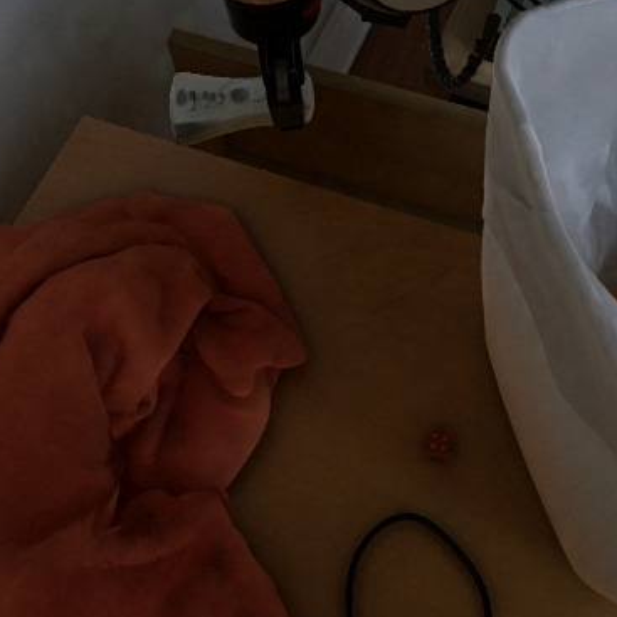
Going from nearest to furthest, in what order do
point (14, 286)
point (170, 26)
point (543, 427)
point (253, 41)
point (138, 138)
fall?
1. point (543, 427)
2. point (14, 286)
3. point (253, 41)
4. point (138, 138)
5. point (170, 26)

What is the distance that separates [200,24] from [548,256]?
2.620 feet

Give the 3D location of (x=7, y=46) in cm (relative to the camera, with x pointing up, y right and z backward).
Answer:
(22.2, -25.5, -63.7)

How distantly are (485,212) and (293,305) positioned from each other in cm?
27.1

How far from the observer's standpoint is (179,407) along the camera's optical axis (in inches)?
20.82

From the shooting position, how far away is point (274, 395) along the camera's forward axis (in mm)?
561

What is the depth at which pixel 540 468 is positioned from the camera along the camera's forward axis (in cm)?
45.4

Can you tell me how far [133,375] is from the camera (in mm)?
476

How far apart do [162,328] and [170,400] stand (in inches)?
2.39

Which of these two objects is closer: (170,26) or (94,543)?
(94,543)

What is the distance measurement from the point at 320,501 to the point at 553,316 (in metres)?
0.294

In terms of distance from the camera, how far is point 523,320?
0.365m

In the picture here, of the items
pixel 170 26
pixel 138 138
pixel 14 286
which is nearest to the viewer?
pixel 14 286

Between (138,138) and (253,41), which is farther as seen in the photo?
(138,138)

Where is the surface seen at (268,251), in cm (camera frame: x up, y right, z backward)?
(4.6, -3.2, -60.7)

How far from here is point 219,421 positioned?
52.1 centimetres

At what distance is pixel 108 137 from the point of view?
2.156 feet

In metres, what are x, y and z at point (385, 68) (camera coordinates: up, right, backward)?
(0.523, 0.169, -1.627)

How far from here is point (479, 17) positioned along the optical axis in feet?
2.420

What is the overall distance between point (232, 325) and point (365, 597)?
7.70 inches

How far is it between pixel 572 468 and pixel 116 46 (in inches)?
25.32

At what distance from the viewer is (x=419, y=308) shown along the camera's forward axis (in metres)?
0.582

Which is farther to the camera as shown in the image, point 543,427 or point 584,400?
point 543,427
